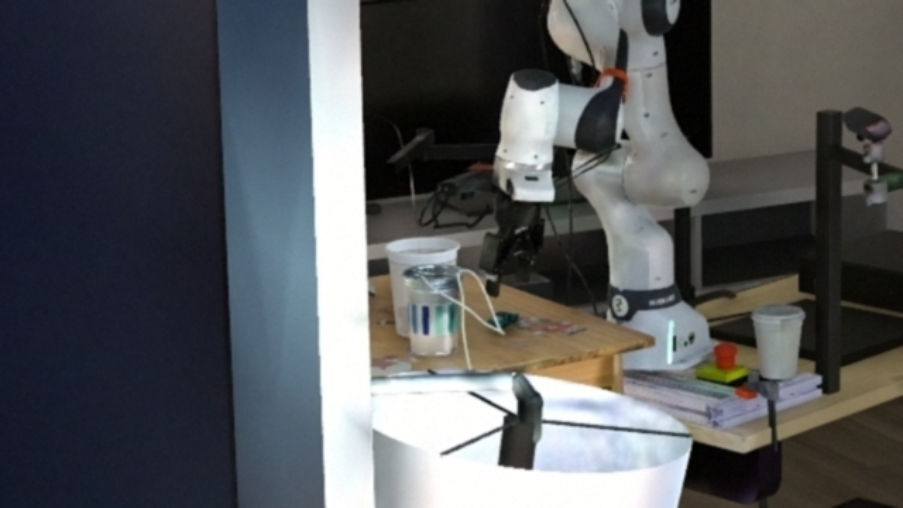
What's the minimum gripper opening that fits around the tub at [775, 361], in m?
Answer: 0.07 meters wide.
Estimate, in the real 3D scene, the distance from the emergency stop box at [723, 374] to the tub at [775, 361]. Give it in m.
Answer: It comes to 0.09 meters.
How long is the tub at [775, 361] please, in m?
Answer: It comes to about 0.13 meters.
